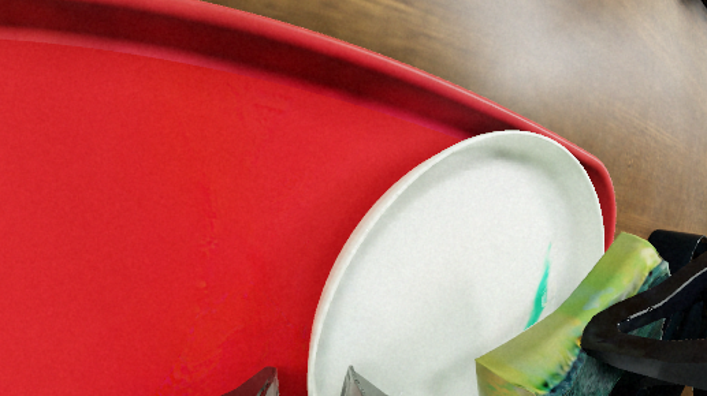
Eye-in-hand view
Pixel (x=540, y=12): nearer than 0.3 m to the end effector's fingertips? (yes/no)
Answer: yes
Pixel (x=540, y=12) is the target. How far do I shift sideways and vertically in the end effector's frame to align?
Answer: 0.115 m right and 0.155 m up
